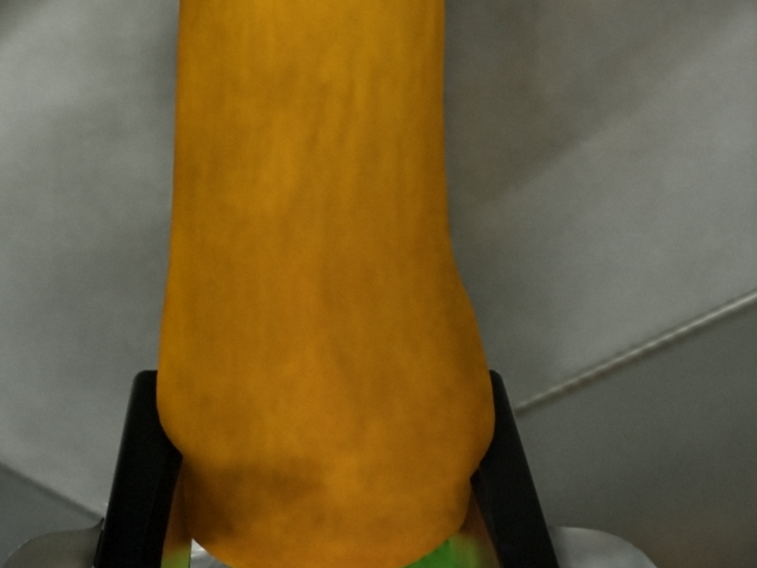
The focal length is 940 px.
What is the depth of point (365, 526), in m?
0.11
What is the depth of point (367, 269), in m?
0.09
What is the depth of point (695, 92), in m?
0.14
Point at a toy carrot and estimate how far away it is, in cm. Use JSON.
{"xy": [342, 232], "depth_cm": 8.8}
